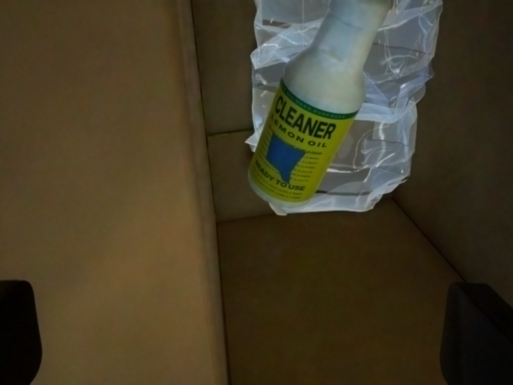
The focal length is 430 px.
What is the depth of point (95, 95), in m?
0.131
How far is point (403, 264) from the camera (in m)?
0.383
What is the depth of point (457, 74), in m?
0.338
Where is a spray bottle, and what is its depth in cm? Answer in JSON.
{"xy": [336, 95], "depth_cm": 31.0}
